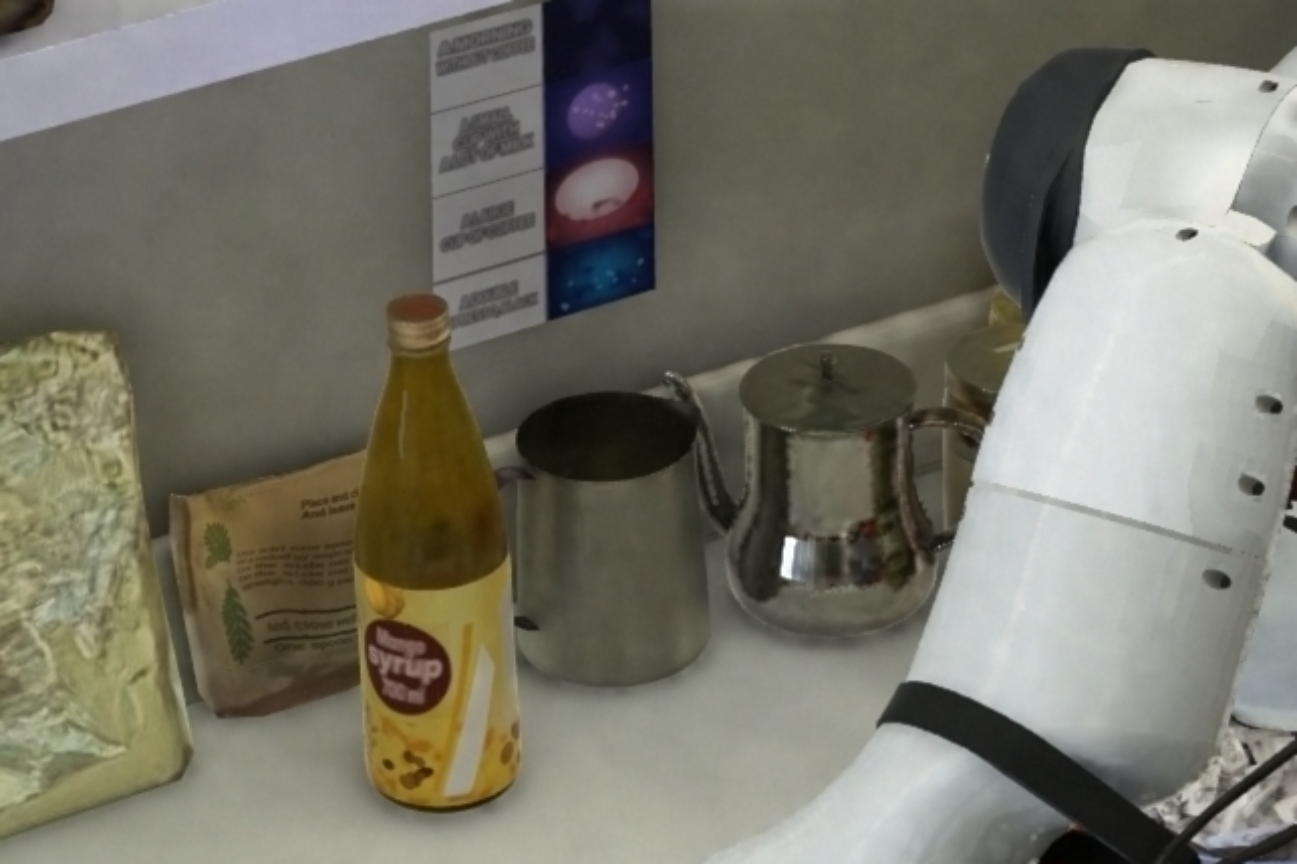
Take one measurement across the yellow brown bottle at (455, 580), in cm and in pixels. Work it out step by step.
Real size ≈ 7.7 cm
Edges: (354, 586), (511, 577)
Apparent size = sqrt((511 - 354)^2 + (586 - 577)^2) = 157 px
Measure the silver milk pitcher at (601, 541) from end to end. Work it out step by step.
Real size ≈ 15.4 cm
Edges: (594, 392), (609, 688)
Apparent size = sqrt((609 - 594)^2 + (688 - 392)^2) = 296 px
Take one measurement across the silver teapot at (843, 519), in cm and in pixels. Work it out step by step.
Real size ≈ 15.2 cm
Edges: (813, 344), (864, 634)
Apparent size = sqrt((864 - 813)^2 + (634 - 344)^2) = 294 px
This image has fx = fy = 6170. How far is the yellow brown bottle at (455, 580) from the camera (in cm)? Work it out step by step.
Depth = focal length * real size / apparent size = 6170 * 7.7 / 157 = 302.6 cm
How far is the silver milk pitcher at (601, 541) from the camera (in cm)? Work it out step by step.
Depth = focal length * real size / apparent size = 6170 * 15.4 / 296 = 321.0 cm
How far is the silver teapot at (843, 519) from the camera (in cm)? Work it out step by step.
Depth = focal length * real size / apparent size = 6170 * 15.2 / 294 = 319.0 cm
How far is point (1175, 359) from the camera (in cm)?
213.5
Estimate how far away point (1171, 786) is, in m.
2.159
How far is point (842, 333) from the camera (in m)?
3.270
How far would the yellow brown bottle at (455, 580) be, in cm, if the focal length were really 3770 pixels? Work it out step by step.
Depth = focal length * real size / apparent size = 3770 * 7.7 / 157 = 184.9 cm
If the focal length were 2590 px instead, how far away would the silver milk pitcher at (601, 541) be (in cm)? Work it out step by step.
Depth = focal length * real size / apparent size = 2590 * 15.4 / 296 = 134.8 cm
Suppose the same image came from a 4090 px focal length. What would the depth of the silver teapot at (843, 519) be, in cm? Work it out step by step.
Depth = focal length * real size / apparent size = 4090 * 15.2 / 294 = 211.5 cm
